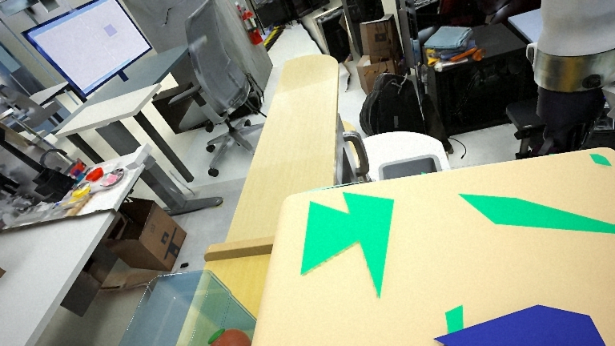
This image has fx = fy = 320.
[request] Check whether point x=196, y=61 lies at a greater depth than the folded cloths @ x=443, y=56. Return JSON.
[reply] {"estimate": true}
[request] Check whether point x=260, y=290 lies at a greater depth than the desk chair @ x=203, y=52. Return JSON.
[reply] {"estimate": false}
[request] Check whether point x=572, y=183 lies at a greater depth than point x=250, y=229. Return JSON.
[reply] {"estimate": false}
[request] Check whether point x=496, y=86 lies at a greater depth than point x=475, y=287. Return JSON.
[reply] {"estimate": true}
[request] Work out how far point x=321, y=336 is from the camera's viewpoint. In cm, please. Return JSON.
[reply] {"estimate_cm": 10.1}
